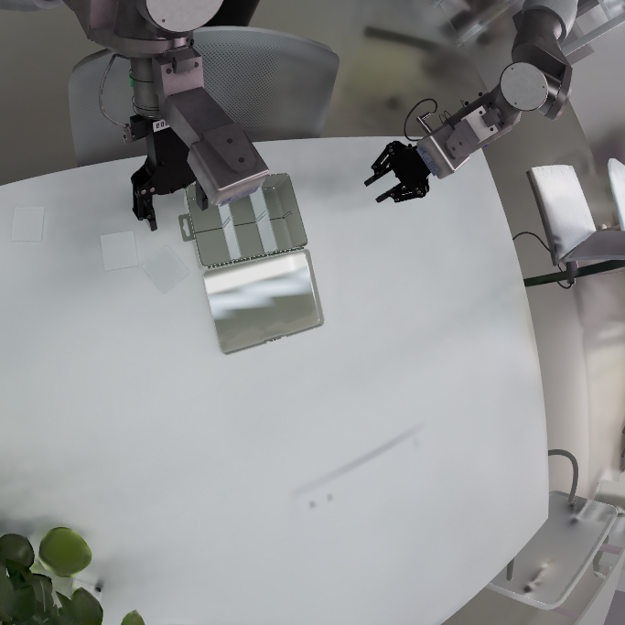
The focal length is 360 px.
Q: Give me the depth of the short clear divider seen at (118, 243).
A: around 18 inches
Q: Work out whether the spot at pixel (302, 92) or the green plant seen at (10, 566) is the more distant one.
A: the spot at pixel (302, 92)
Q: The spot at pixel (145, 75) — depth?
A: around 9 inches
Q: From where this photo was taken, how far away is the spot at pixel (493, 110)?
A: around 13 inches
